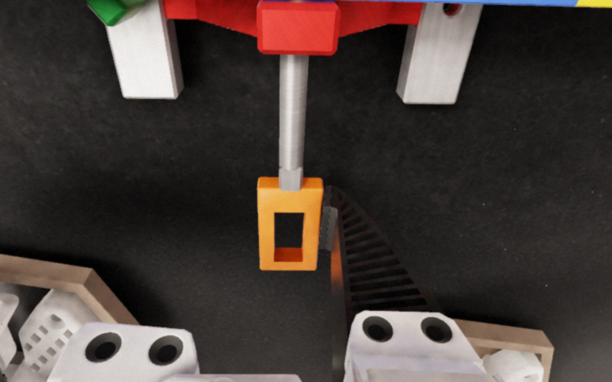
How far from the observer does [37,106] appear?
0.418 ft

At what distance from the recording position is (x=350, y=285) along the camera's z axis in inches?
2.99

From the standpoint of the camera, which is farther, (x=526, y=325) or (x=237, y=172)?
(x=526, y=325)

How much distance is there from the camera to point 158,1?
0.102 meters

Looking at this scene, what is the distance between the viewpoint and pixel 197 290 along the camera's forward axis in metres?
0.186

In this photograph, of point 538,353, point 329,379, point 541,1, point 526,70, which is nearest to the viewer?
point 541,1

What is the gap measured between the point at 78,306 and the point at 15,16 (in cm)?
11.6

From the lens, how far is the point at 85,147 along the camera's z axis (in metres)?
0.138

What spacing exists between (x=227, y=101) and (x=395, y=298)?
0.092 metres

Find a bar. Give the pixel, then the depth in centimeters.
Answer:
(450, 39), 11.2 centimeters

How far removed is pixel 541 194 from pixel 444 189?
0.043 metres

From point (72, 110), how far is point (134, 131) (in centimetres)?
2.2

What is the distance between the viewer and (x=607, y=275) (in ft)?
0.638

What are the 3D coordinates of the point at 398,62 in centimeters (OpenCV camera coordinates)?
(3.1, -4.4, 12.6)

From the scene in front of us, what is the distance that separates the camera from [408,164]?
5.90 inches

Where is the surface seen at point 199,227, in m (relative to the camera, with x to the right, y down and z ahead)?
(-0.049, 0.017, 0.163)

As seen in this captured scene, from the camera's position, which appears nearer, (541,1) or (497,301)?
(541,1)

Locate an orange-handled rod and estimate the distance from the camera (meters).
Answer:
(299, 194), 0.109 meters

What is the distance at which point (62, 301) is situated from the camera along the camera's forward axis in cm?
15.1
